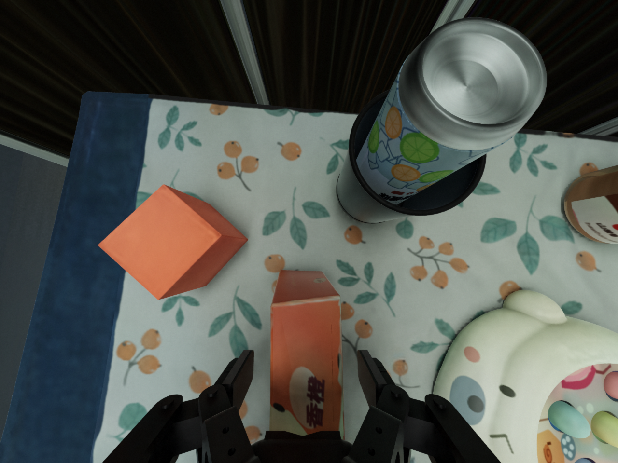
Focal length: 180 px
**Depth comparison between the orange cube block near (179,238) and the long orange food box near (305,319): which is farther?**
the orange cube block

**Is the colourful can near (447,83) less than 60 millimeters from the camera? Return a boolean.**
false

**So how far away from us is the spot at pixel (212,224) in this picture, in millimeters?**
151 millimeters

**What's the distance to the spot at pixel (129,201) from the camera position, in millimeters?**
216 millimeters

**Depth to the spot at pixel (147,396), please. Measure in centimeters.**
19.4 centimeters

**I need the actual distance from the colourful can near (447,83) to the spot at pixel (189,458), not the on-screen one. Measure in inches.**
14.7 inches

